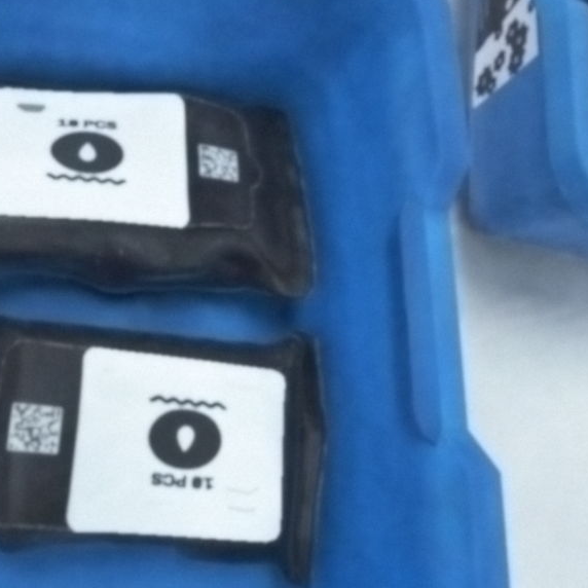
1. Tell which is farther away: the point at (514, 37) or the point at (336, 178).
point at (514, 37)
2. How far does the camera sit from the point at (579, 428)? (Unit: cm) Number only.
28.7
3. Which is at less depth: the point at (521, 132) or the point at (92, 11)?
point at (92, 11)
